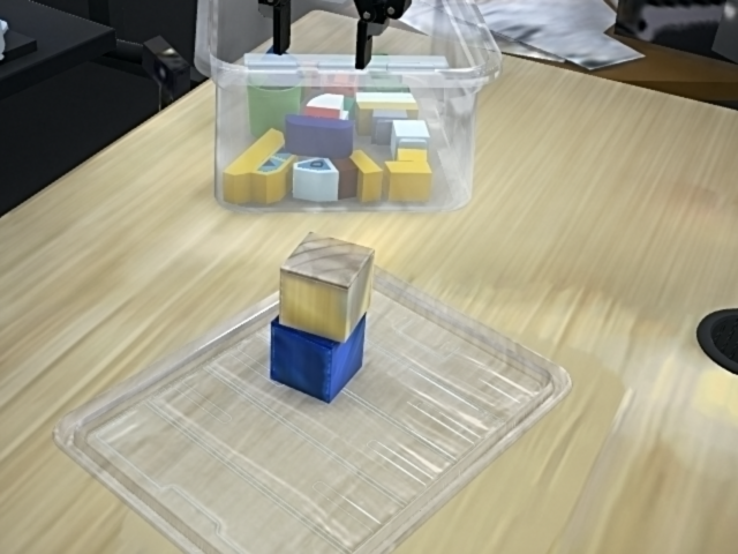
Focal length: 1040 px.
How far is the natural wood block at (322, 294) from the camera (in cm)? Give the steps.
Physical size ~ 6.8 cm
Edge pixels: (312, 333), (338, 238)
Apparent size = sqrt((338 - 312)**2 + (333 - 238)**2) = 98 px
Distance from the camera = focal length * physical size / apparent size = 1040 * 6.8 / 98 = 72.2 cm
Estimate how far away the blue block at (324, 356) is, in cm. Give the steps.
Physical size ~ 7.0 cm
Edge pixels: (270, 355), (363, 358)
Apparent size = sqrt((363 - 270)**2 + (358 - 355)**2) = 93 px
Distance from the camera = focal length * physical size / apparent size = 1040 * 7.0 / 93 = 78.3 cm
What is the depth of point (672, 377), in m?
0.788
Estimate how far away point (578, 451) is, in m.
0.717
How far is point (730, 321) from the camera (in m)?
0.850
